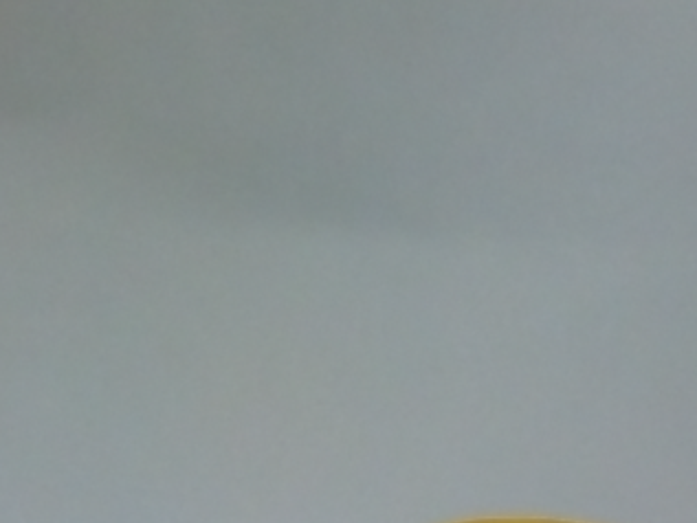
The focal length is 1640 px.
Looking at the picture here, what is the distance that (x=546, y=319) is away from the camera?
1.156 feet

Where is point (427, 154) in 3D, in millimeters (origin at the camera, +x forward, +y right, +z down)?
(379, 18, -24)

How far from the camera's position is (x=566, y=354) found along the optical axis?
34.7 cm

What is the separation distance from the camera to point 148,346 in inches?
13.21

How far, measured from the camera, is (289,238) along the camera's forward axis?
1.176 feet

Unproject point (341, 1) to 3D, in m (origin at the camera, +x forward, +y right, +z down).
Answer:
(0.408, -0.002, -0.063)

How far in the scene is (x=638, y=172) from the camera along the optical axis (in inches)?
15.06

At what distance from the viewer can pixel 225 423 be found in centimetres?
32.6

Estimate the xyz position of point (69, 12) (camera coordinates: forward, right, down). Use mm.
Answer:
(395, -67, -60)

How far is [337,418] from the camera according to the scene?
0.33m

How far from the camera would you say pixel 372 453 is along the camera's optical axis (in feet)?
1.07

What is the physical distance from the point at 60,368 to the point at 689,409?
12.8 cm

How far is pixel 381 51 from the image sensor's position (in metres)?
0.40
